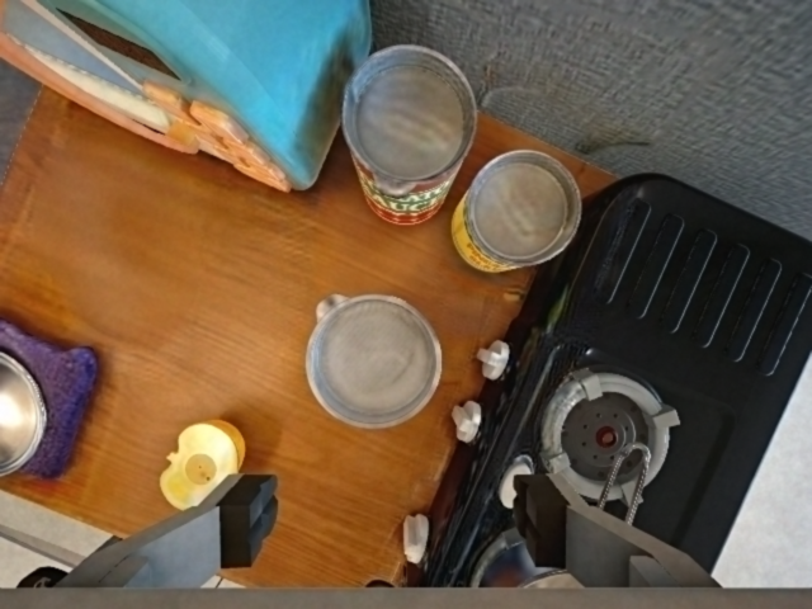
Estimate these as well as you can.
Looking at the tomato sauce can near (x=388, y=108), how wide is it?
1) 14 cm
2) 6 cm
3) 31 cm
4) 67 cm
Answer: 2
How far back from the lens is the yellow can near (x=486, y=223)?
1) 18 cm
2) 9 cm
Answer: 1
Depth check: which is nearer the camera, the stove knob near (x=468, y=425) or the tomato sauce can near (x=388, y=108)?
1) the stove knob
2) the tomato sauce can
Answer: 2
What distance is the purple cloth from the camera at?
1) 54 cm
2) 21 cm
3) 34 cm
Answer: 2
